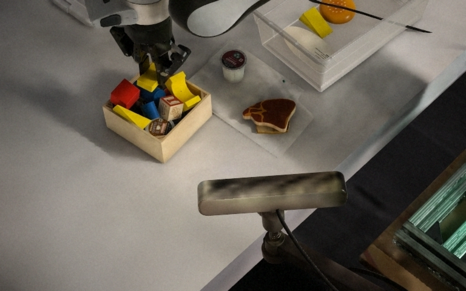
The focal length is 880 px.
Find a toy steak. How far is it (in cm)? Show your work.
Position in the image: (264, 111)
Edges: (251, 105), (291, 117)
Size in pixels = √((291 - 251)² + (117 - 105)²) = 42 px
Actual size ≈ 7.3 cm
Distance = focal length · actual size / size in pixels = 880 · 7.3 / 42 = 153.0 cm
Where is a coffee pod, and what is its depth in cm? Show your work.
Position in the image: (228, 60)
Edges: (233, 49), (233, 83)
Size in pixels = 83 - 49 = 34 px
Actual size ≈ 6.1 cm
Distance = focal length · actual size / size in pixels = 880 · 6.1 / 34 = 157.9 cm
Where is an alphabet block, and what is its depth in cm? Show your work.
Position in the image: (170, 103)
Edges: (168, 121), (173, 94)
Size in pixels = √((173 - 168)² + (121 - 94)²) = 27 px
Actual size ≈ 4.9 cm
Distance = focal length · actual size / size in pixels = 880 · 4.9 / 27 = 159.7 cm
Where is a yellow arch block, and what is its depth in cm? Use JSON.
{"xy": [179, 84], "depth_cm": 151.3}
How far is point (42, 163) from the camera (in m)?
1.50
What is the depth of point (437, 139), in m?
2.82
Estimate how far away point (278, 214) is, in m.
1.02
